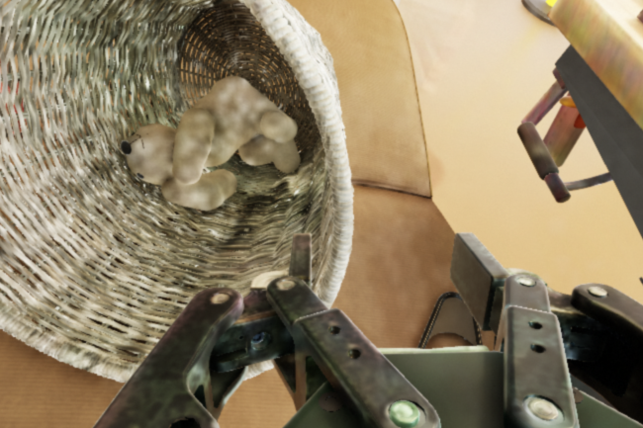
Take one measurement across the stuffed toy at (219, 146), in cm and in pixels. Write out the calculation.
Physical size ≈ 13.3 cm
Edges: (158, 184), (280, 110)
Size in pixels = √((280 − 158)² + (184 − 110)²) = 143 px
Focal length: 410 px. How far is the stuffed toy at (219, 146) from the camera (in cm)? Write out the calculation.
Distance = focal length × physical size / size in pixels = 410 × 13.3 / 143 = 38.1 cm
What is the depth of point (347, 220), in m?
0.193
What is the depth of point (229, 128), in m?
0.397
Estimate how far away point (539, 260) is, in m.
1.203
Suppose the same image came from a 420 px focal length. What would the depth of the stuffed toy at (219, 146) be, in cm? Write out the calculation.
Distance = focal length × physical size / size in pixels = 420 × 13.3 / 143 = 39.1 cm
